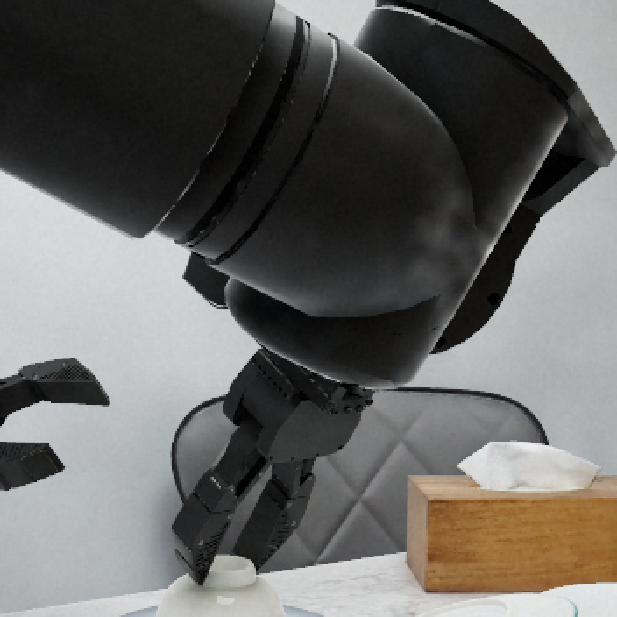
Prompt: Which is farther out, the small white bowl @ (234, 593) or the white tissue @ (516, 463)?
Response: The white tissue is further away.

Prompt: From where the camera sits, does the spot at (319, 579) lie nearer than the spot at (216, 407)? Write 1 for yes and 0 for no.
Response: 1

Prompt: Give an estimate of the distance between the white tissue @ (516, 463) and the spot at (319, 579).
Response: Around 0.222m.

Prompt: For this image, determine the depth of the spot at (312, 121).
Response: 0.318m.

